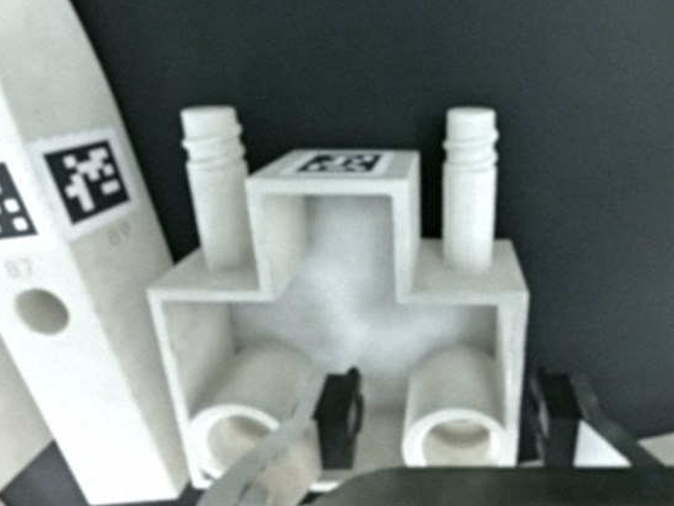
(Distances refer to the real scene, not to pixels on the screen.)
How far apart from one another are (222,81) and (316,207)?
4.7 centimetres

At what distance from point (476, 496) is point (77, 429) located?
0.15 meters

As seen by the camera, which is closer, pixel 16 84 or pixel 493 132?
pixel 493 132

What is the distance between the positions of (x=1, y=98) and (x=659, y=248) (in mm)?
184

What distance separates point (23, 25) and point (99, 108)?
0.99 inches

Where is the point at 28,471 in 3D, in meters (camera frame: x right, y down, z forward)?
(-0.117, 0.083, 0.230)

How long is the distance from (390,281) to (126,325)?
0.253 ft

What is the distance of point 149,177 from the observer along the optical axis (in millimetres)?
146

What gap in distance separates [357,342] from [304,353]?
0.02 meters

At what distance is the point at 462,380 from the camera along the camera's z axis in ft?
0.41

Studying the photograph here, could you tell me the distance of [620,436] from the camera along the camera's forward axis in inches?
3.44

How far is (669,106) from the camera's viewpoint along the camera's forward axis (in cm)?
8.6

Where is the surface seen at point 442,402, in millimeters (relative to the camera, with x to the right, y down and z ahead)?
(34, 41, 119)

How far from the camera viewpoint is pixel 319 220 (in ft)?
0.42

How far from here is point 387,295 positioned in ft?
0.44

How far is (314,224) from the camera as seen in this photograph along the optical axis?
0.13m

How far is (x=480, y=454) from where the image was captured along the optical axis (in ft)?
0.42

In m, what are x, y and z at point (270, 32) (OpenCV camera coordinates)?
(-0.017, -0.066, 0.112)

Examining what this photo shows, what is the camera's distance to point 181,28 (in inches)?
4.68
